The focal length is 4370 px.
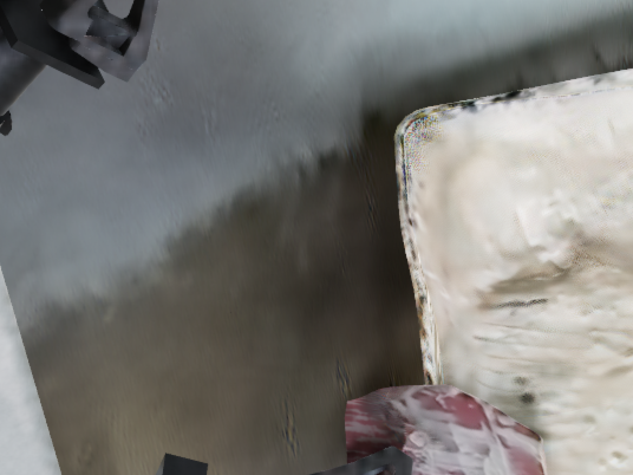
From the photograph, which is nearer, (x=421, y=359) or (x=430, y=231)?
(x=430, y=231)

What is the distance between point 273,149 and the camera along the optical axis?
2.696m

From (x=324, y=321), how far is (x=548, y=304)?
287 mm

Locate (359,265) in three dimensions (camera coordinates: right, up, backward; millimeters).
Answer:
(28, -18, -2797)

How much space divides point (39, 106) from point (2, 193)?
6.9cm

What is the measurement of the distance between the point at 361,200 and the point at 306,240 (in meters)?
0.044

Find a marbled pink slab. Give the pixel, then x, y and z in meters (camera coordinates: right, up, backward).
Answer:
(497, 468), at (0.102, -0.130, -2.454)

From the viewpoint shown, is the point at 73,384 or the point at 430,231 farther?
the point at 73,384

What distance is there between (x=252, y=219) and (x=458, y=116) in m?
0.187

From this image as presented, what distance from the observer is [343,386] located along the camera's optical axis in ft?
9.420

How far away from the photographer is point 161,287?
274.2 centimetres

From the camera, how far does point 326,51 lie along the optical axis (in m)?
2.658

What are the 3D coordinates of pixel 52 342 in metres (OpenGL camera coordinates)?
(-0.165, -0.065, -2.743)

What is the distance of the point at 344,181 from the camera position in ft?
8.967

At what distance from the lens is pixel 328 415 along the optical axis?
2887 millimetres

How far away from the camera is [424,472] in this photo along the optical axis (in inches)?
95.96

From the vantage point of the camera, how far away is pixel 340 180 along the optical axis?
2.732 metres
